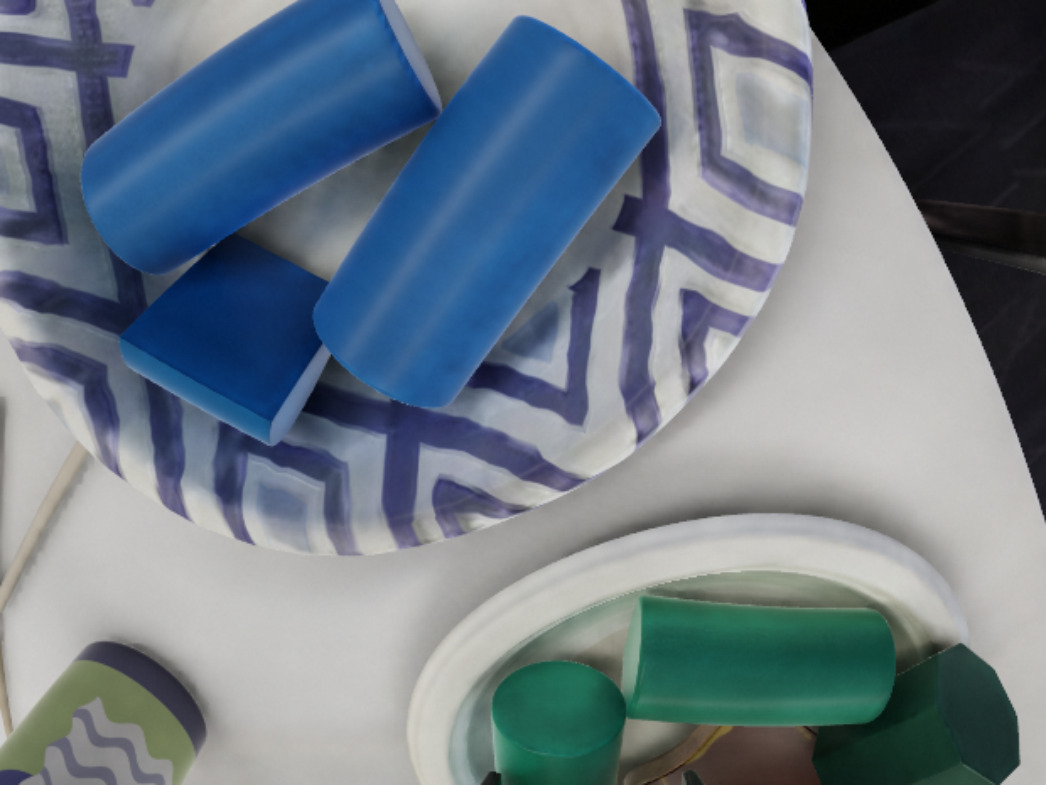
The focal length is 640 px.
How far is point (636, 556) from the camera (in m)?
0.122
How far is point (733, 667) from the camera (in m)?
0.120
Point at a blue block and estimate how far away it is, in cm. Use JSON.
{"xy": [258, 382], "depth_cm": 9.3}
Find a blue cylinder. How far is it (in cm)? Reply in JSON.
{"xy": [405, 341], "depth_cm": 9.4}
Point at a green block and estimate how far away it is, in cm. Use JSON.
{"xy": [572, 753], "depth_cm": 11.4}
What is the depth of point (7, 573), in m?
0.140
